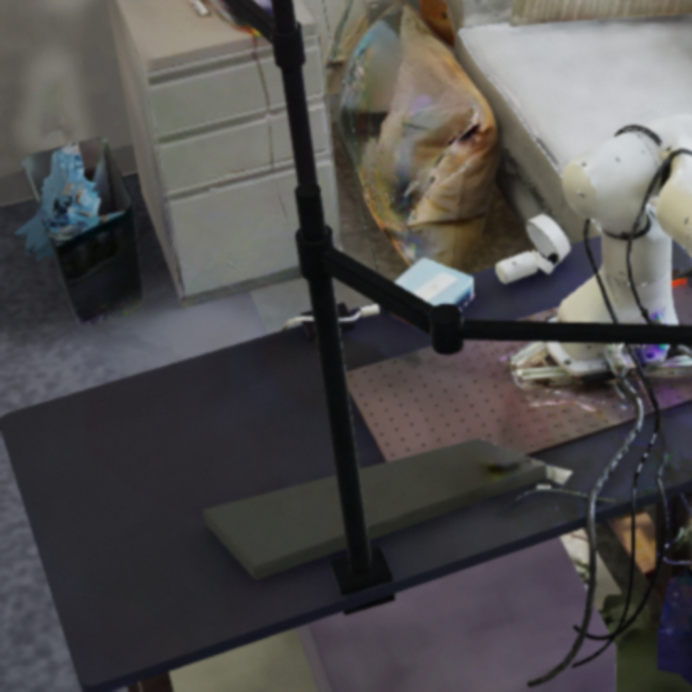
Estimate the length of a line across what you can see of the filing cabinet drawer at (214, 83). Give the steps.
Real size: about 13.9 cm
Edge pixels: (209, 57), (222, 117)
Apparent size = sqrt((222 - 209)^2 + (117 - 57)^2) = 61 px
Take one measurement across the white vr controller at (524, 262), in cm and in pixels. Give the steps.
Real size: about 13.4 cm
Edge pixels: (506, 283), (557, 226)
Apparent size = sqrt((557 - 506)^2 + (283 - 226)^2) = 76 px
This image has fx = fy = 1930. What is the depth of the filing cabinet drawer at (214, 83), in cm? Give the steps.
Depth = focal length * real size / apparent size = 1930 * 13.9 / 61 = 439.8 cm
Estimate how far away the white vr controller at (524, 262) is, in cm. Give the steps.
Depth = focal length * real size / apparent size = 1930 * 13.4 / 76 = 340.3 cm
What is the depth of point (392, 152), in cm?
442.6
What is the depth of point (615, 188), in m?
2.90
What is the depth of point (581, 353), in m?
3.11
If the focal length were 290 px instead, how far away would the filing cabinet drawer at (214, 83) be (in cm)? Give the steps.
Depth = focal length * real size / apparent size = 290 * 13.9 / 61 = 66.1 cm
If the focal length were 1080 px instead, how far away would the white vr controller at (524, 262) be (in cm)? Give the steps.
Depth = focal length * real size / apparent size = 1080 * 13.4 / 76 = 190.4 cm
